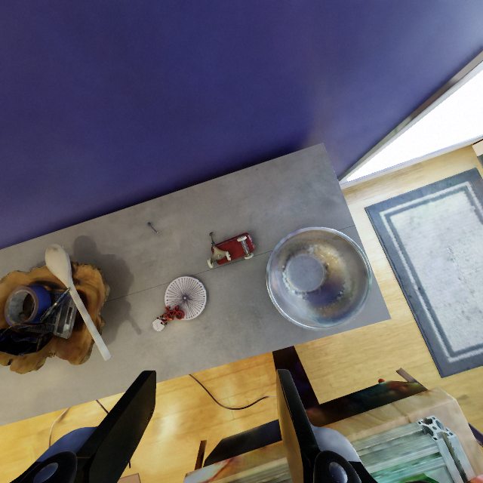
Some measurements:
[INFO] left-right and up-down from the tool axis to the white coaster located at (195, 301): left by 97mm; down by 50mm
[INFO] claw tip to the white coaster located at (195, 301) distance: 323mm
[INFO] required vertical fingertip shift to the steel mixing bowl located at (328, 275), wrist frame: up by 15mm
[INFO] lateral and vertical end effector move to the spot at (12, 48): left by 188mm; up by 250mm
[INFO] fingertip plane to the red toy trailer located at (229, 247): 281mm
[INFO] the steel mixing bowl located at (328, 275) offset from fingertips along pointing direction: 286mm
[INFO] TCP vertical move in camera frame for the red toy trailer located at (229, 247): up
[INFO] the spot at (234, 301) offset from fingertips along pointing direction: 306mm
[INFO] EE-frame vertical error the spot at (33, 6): up by 264mm
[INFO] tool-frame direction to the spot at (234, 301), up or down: down
